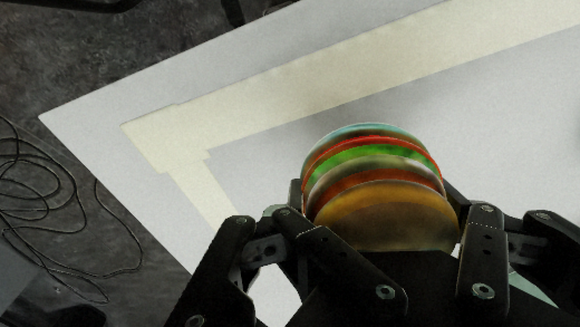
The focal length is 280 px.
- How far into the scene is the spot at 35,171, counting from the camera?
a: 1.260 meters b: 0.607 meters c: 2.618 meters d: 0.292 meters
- a
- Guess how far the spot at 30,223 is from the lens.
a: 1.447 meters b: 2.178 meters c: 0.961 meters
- a
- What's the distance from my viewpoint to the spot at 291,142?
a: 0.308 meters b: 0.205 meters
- b
